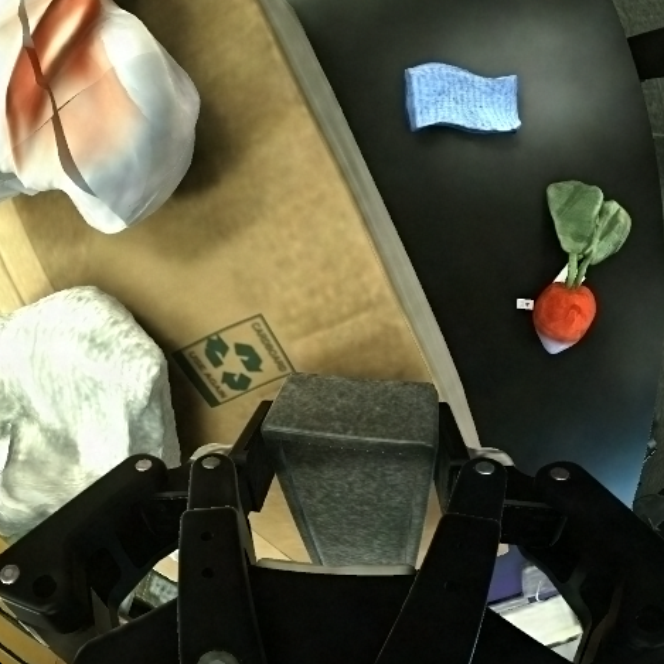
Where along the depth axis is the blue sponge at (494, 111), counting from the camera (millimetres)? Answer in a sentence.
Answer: Its depth is about 272 millimetres.
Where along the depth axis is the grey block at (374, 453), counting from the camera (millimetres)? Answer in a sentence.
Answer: Its depth is about 102 millimetres.
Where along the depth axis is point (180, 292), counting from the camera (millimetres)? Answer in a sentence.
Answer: Its depth is about 131 millimetres.
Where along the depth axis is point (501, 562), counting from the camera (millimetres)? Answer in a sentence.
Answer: Its depth is about 735 millimetres.
